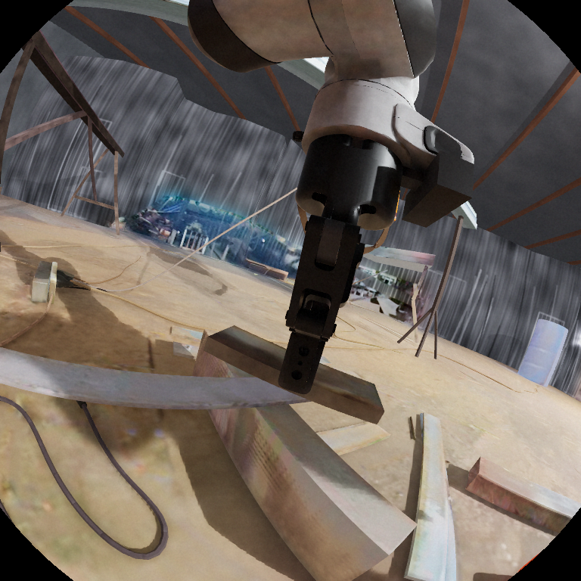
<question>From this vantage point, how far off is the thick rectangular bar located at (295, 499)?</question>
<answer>15.5 centimetres.</answer>
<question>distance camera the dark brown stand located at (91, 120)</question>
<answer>98.1 centimetres.</answer>
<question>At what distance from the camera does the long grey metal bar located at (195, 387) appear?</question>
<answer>21.9 centimetres.</answer>
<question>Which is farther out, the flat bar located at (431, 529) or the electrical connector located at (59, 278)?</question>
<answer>The electrical connector.</answer>
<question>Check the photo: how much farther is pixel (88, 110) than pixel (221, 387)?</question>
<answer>61.5 centimetres.</answer>
